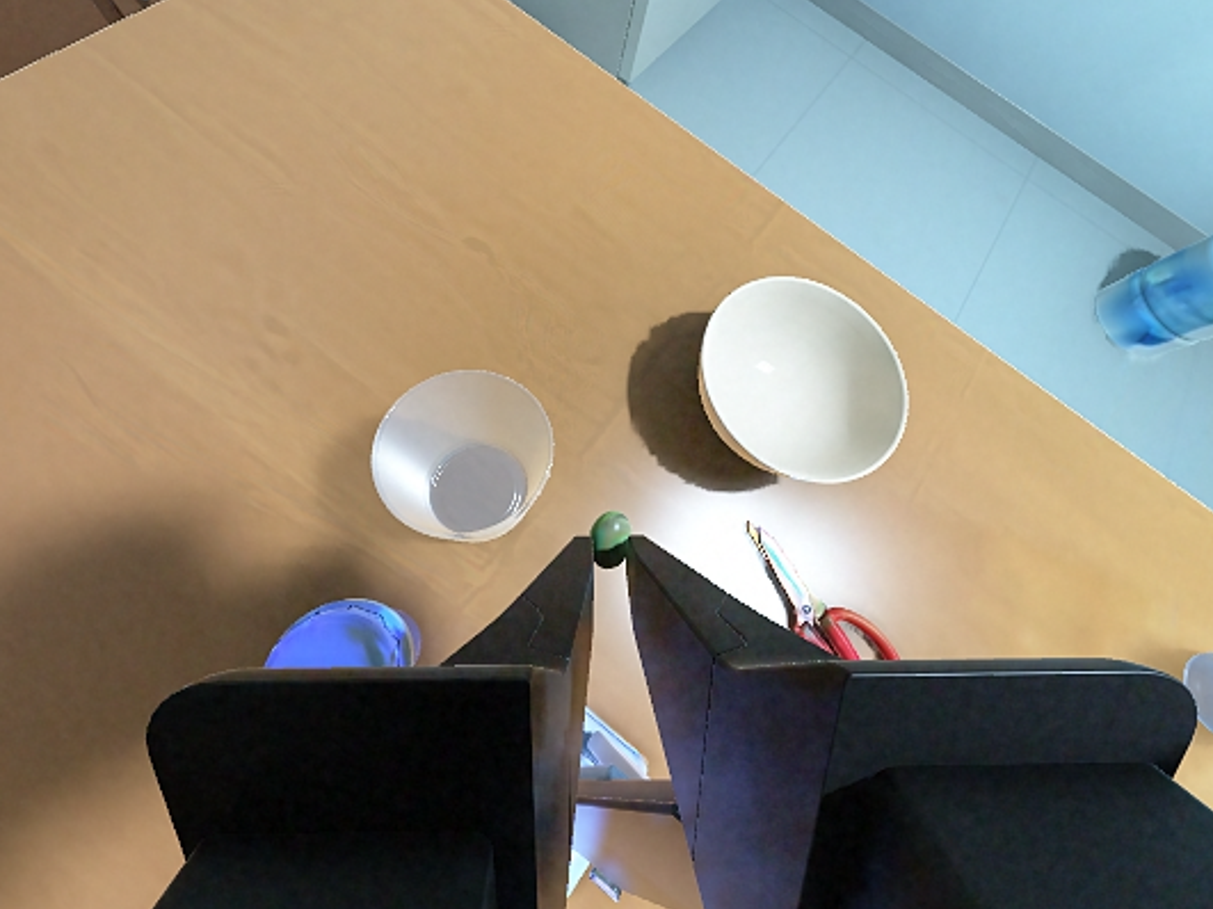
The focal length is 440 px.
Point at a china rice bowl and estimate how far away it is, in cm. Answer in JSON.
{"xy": [846, 407], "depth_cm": 32.0}
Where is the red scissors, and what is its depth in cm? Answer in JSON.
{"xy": [780, 567], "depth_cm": 30.1}
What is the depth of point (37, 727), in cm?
22.4
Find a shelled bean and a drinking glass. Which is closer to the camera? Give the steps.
Shelled bean: pixel (606, 542), depth ≈ 10.1 cm
Drinking glass: pixel (448, 457), depth ≈ 27.9 cm
Depths: 10.1 < 27.9
Closer: shelled bean
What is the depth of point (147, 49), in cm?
34.3
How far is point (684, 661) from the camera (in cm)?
6.5
